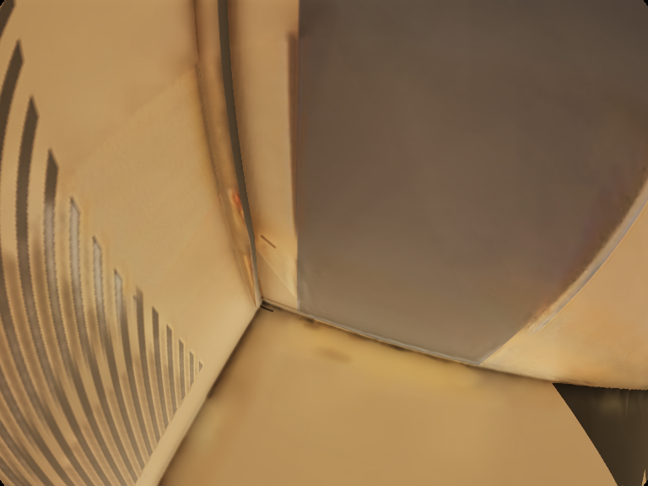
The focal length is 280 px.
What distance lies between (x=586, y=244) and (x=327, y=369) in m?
0.176

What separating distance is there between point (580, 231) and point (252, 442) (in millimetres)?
215

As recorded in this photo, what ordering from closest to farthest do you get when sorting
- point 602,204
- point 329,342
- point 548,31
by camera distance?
point 548,31
point 602,204
point 329,342

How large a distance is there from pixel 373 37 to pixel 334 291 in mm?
142

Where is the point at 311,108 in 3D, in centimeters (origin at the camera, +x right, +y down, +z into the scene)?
(-0.5, -5.2, 9.9)

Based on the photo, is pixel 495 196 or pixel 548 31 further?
pixel 495 196

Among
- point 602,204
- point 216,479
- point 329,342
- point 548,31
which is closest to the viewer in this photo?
point 548,31

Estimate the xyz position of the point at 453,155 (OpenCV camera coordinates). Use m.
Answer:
(0.048, -0.032, 0.091)

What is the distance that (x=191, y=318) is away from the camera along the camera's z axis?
0.425ft

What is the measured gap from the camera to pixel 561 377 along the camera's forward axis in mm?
154

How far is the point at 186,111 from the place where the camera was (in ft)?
0.296

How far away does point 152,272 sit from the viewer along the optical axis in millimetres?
97

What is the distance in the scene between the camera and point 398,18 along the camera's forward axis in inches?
2.58

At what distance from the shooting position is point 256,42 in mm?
86

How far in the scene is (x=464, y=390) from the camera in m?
0.168

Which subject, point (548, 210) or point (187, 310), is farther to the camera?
point (187, 310)

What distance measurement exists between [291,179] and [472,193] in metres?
0.080

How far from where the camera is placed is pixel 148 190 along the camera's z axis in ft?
0.277

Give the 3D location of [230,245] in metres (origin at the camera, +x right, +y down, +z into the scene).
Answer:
(-0.054, 0.002, 0.155)

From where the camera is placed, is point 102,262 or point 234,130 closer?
point 102,262

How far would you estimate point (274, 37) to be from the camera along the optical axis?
3.25 inches

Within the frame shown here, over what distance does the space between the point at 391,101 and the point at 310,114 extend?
0.032 meters

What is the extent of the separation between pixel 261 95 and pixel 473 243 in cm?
11.3
